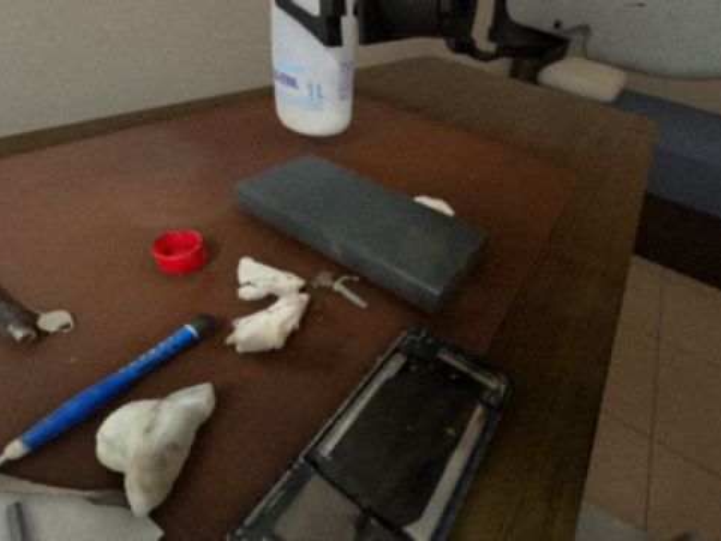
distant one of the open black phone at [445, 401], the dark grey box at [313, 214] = dark grey box
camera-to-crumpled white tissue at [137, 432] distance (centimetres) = 16.8
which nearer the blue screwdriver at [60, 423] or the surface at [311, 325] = blue screwdriver at [60, 423]
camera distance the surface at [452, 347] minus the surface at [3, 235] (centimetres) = -7.2
